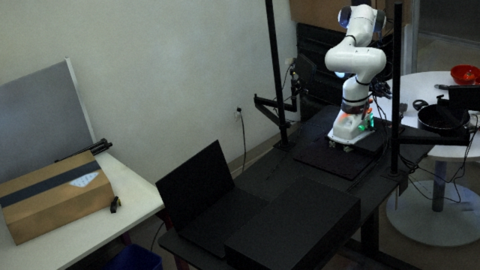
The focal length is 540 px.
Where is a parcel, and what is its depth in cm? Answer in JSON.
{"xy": [31, 200], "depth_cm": 245.9}
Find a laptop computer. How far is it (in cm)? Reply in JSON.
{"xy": [193, 199], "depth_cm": 211.0}
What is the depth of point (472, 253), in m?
2.953
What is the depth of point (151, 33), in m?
3.065
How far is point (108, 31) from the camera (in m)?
2.884
